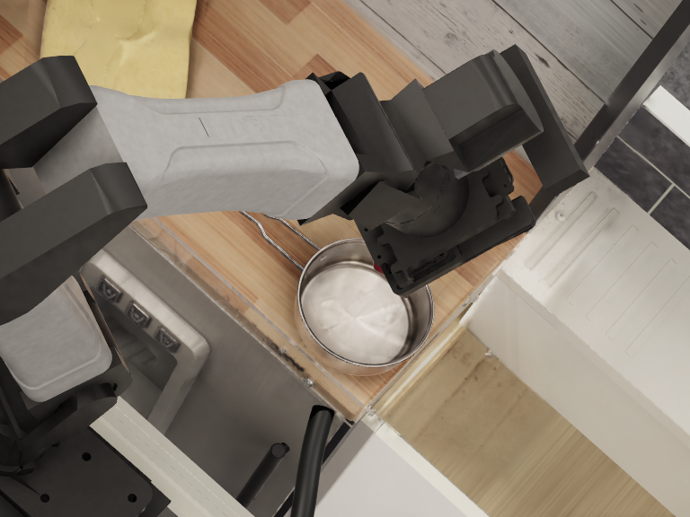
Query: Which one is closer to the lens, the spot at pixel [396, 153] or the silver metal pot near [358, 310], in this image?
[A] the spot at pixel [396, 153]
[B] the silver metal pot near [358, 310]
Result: [A]
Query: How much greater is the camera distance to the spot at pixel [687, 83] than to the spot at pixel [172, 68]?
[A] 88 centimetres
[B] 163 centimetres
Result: [A]
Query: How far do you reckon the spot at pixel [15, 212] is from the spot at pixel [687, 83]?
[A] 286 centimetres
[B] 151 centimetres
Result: [B]
